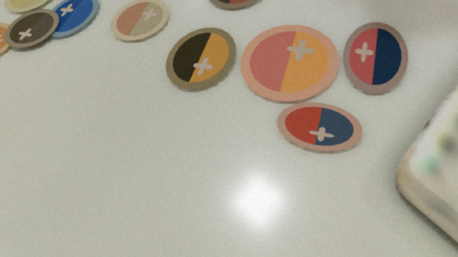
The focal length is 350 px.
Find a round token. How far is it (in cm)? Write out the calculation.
Location: (135, 17)
Edges: (111, 30), (168, 8)
Size in pixels = √((168 - 111)² + (30 - 8)²) = 61 px
True size ≈ 5.0 cm
Distance = focal length · true size / size in pixels = 350 · 5.0 / 61 = 28.7 cm
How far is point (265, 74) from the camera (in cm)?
24.4
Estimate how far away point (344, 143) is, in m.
0.206
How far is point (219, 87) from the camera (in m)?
0.246
